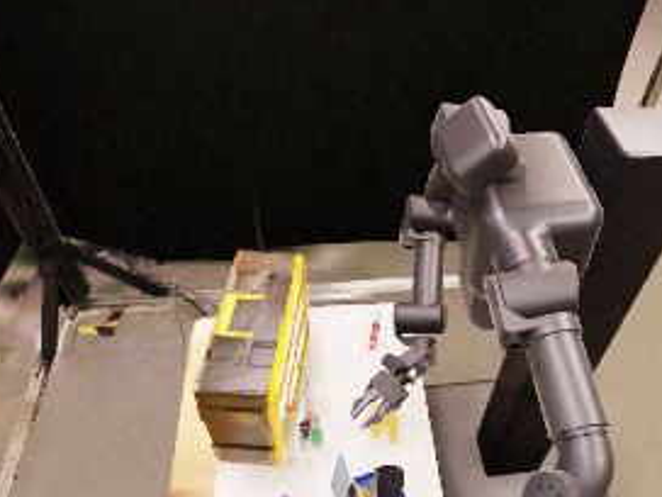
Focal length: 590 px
Operator: Give me the depth of the surface at (x=346, y=352). Report lengths in cm. Reply in plain English.
Robot: 159 centimeters or so.
Operator: Which is at less depth: the surface at (x=154, y=179) or the surface at (x=186, y=25)? Reply in plain English.
Robot: The surface at (x=186, y=25) is closer.
Operator: Tell me if the surface at (x=105, y=6) is farther away than the surface at (x=203, y=169).
Robot: nope
Operator: So how far away from us is the surface at (x=186, y=220) in this picture? Report lengths in cm. Reply in plain English.
Robot: The surface at (x=186, y=220) sits about 254 centimeters away.
Operator: camera to the surface at (x=23, y=349) distance pls
Report lengths in cm. Reply in plain English.
Robot: The surface at (x=23, y=349) sits about 239 centimeters away.
Operator: I'm wondering how far the surface at (x=154, y=179) is from the surface at (x=203, y=169). Report lengths in cm. Reply in plain English.
Robot: They're about 19 centimeters apart.
